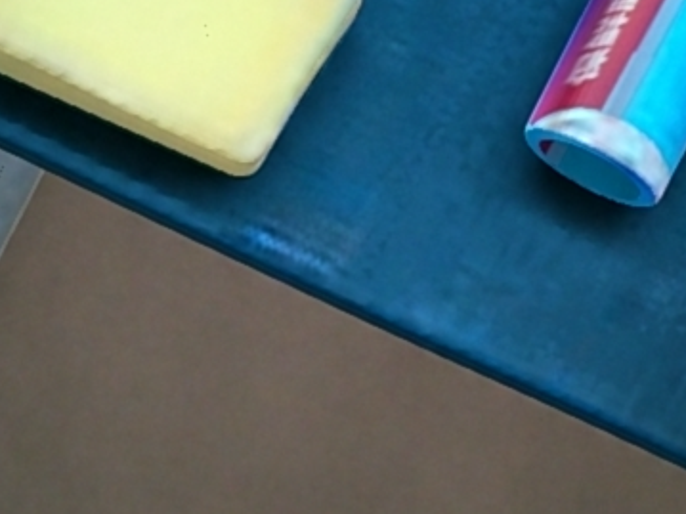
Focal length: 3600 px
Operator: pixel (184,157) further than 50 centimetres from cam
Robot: yes
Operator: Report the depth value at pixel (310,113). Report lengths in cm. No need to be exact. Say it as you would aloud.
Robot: one hundred eleven centimetres
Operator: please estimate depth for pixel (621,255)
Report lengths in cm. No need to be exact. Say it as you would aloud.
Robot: one hundred ten centimetres
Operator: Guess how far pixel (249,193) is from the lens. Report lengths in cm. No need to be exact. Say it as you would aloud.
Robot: one hundred ten centimetres
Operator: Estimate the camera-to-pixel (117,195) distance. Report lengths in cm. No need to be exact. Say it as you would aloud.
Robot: one hundred ten centimetres
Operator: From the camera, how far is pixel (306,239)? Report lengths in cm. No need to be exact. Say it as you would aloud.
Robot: one hundred ten centimetres
